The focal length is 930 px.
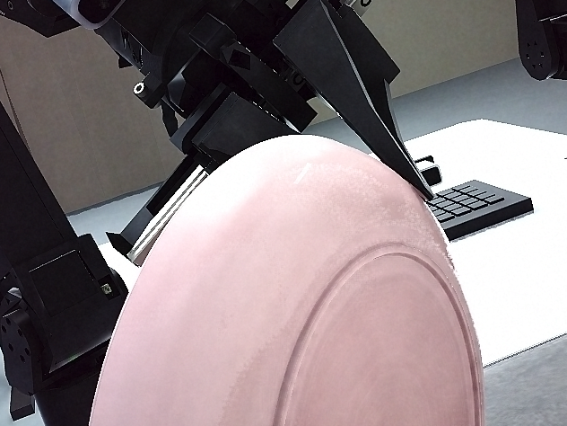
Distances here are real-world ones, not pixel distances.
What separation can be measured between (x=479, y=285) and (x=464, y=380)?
47.9 cm

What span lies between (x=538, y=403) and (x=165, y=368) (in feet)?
1.391

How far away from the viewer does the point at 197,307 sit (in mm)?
220

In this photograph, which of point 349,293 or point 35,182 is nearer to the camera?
point 349,293

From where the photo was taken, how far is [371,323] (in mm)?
265

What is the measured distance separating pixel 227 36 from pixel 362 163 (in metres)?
0.090

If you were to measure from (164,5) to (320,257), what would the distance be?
0.162m

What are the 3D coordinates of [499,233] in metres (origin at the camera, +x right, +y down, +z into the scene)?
(0.208, 0.019, 0.893)

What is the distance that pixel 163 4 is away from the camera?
36.4cm

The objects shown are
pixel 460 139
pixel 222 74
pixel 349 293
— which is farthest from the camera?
pixel 460 139

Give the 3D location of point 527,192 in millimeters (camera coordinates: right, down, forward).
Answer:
(260, -22, 988)

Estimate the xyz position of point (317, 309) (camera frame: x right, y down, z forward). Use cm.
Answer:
(0.9, 2.5, 23.9)

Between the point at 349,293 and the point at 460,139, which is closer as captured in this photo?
the point at 349,293

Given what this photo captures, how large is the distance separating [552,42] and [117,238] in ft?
2.316

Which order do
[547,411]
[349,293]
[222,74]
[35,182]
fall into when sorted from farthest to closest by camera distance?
[35,182] → [547,411] → [222,74] → [349,293]

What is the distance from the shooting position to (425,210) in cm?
30.4

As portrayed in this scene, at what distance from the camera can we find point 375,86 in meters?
0.370

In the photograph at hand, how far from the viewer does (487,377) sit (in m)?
0.638

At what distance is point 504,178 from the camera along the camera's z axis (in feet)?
3.480

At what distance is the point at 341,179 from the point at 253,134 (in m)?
0.074

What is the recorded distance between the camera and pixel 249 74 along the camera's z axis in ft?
1.126

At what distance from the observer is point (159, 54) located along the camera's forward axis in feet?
1.209

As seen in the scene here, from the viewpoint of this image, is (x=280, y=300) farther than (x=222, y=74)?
No
